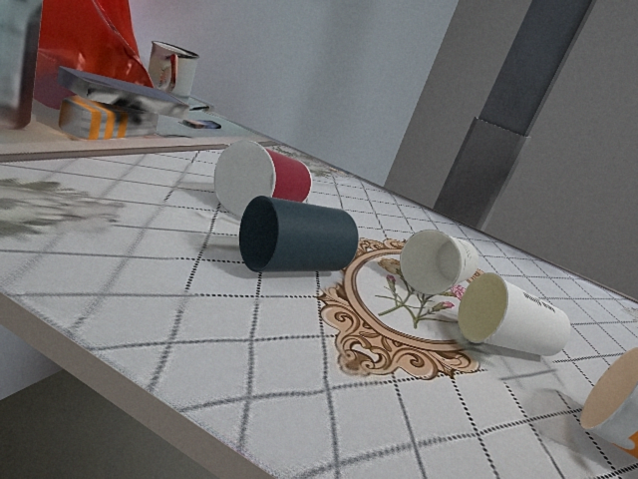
The distance between the lens and the white paper cup at <533, 323> is 45.0cm.
Along the camera's viewing axis, the dark teal cup at <265, 233> is 48.9cm out.
The distance between the lens and the surface at <494, 112> is 121.7cm.
The depth at the surface at <484, 219> is 127.7cm.
The direct distance between the surface at <519, 135> and the white paper cup at <533, 323> works out to 86.7cm.
